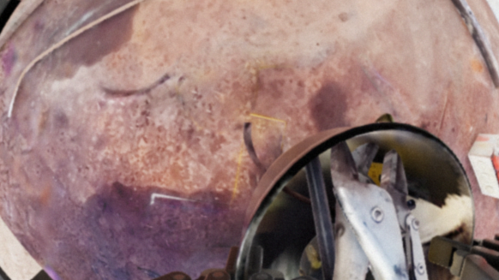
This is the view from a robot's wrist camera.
the white outlet box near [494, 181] forward separation from the jaw tips along the approach axis: 0.153 meters
required lateral move for the white outlet box: Right
depth reading for the thin bent rod near [10, 112]: 0.206 meters
the thin bent rod near [10, 112] in-plane end effector correction: Left: 0.312 meters; up: 0.129 meters
Wrist camera up/down from the tool axis toward the white outlet box: Up
